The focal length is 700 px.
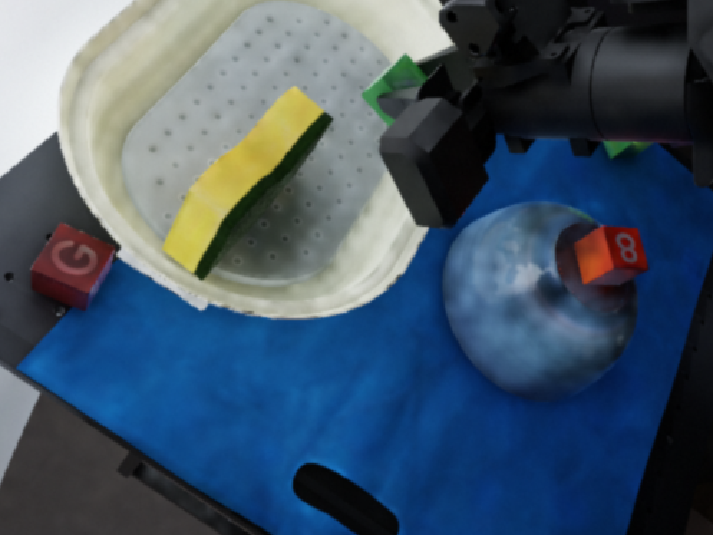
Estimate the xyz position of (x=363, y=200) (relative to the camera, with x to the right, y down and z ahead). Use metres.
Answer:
(0.005, -0.046, 0.482)

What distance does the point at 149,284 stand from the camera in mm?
412

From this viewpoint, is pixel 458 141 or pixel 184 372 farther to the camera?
pixel 184 372

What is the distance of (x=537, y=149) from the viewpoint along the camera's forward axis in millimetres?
576

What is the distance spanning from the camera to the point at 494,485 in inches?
17.52

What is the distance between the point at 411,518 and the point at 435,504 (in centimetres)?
1.9

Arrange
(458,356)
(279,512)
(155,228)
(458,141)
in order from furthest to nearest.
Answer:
1. (458,356)
2. (155,228)
3. (279,512)
4. (458,141)

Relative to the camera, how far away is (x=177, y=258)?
1.330 feet

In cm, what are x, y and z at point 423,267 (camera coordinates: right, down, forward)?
(4.7, 0.0, 48.8)

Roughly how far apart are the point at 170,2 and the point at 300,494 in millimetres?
301

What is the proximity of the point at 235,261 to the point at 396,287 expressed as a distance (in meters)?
0.11

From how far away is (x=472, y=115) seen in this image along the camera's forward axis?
382 mm

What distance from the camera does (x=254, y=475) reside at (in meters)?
0.39

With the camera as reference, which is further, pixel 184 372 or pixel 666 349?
pixel 666 349

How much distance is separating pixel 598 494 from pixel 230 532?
698 mm

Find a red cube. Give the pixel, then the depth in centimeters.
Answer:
[76,286], 36.7 centimeters

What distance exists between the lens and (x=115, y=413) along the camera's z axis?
37.9 centimetres

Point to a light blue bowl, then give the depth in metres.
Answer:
(514,289), 0.441 metres

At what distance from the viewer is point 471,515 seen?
0.43 meters
